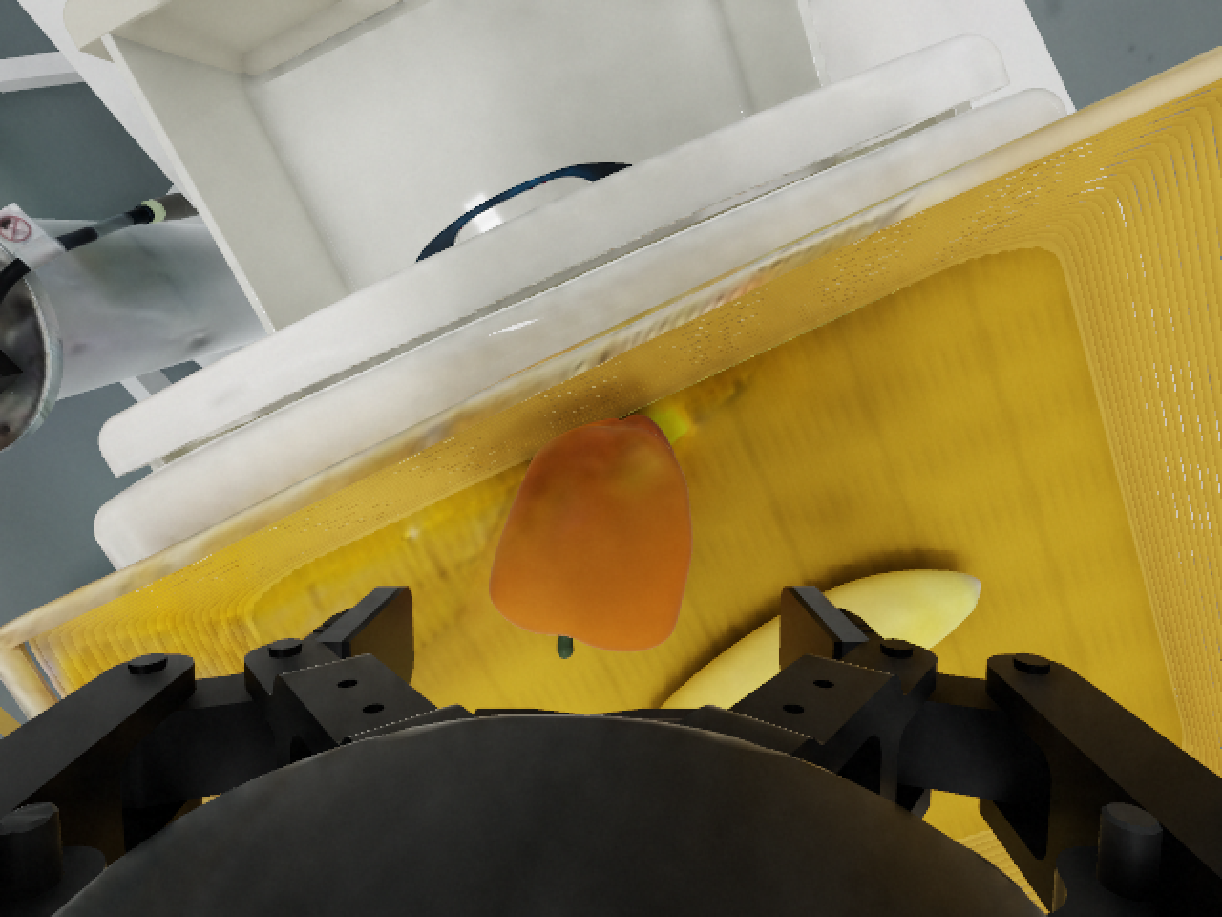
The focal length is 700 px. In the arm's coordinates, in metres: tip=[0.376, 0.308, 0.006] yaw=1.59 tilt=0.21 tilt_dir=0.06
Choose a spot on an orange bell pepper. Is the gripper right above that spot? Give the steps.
Orange bell pepper: pixel (602, 581)
Where the gripper would land: (599, 532)
Error right in the picture ≈ 0.001 m
Error up in the picture ≈ -0.016 m
Picture right, in the arm's axes = (cos(yaw), sin(yaw)) = (cos(1.59), sin(1.59)) = (-0.019, 1.000)
Picture up, in the arm's axes = (-sin(yaw), cos(yaw)) = (-1.000, -0.019)
Move = error right × picture right + error up × picture up = 0.001 × (-0.019, 1.000) + (-0.016) × (-1.000, -0.019) = (0.016, 0.001) m
Target = tip + move = (0.376, 0.308) + (0.016, 0.001) = (0.392, 0.309) m
Length of the move = √(0.016² + 0.001²) = 0.016 m
Lined up (within 0.02 m)? 0.016 < 0.02, so yes
